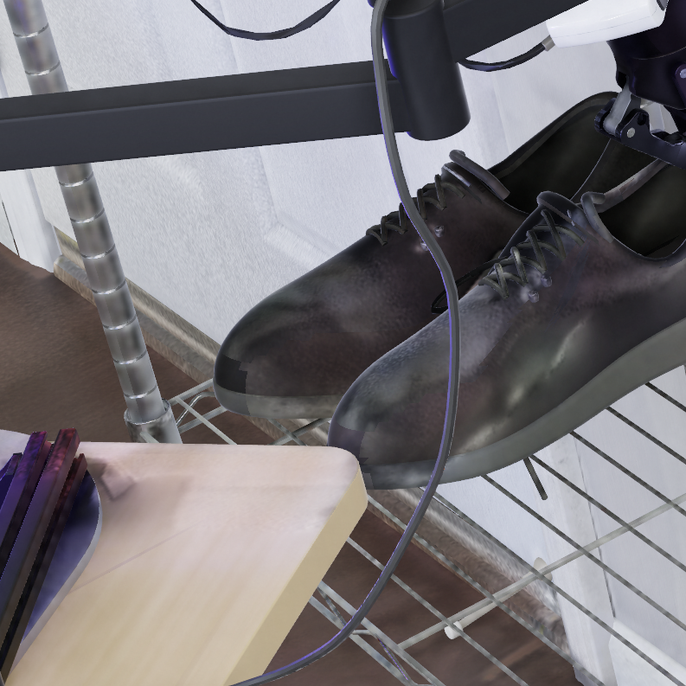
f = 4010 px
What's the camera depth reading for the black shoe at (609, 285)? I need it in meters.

2.30 m

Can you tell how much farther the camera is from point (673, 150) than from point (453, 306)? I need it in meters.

0.73 m

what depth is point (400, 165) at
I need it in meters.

1.53 m

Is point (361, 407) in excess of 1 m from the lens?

Yes

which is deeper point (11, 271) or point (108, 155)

Point (11, 271)

